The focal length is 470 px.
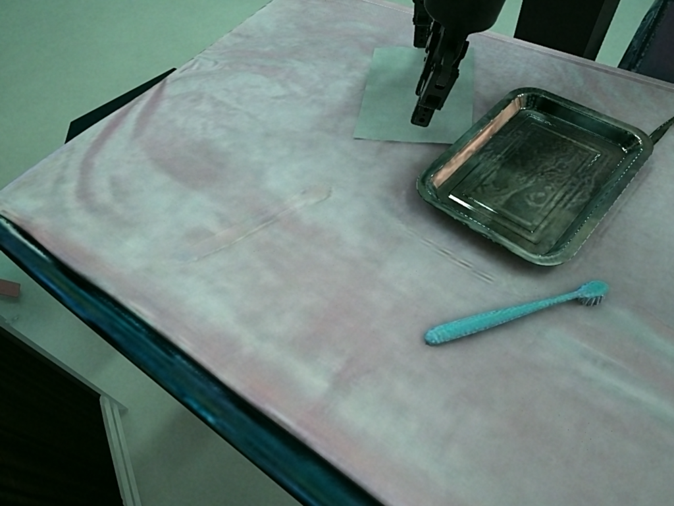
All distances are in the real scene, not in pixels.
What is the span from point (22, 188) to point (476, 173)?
0.58 m

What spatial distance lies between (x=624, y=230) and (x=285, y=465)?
1.382 ft

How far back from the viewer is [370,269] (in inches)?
19.50

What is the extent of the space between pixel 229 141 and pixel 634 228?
498mm

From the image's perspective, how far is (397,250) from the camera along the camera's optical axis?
0.51 meters

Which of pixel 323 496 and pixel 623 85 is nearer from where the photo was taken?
pixel 323 496

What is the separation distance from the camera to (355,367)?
432 mm

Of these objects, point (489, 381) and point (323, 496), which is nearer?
point (323, 496)

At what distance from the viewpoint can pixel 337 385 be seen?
1.385 feet

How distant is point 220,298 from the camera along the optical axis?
485 millimetres

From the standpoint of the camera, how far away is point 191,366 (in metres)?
0.45

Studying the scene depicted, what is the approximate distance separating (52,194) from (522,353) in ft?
1.90

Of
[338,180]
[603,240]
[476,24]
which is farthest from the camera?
[338,180]

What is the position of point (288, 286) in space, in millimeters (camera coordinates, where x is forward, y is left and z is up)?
(490, 51, -35)

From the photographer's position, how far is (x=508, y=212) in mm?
524

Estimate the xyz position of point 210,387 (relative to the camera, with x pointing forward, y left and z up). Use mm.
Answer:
(436, 118, -126)

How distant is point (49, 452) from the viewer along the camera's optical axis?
775mm

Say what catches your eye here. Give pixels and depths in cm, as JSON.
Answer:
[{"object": "light blue brush", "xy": [431, 336], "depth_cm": 43.9}, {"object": "metal tray", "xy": [538, 165], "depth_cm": 56.3}]
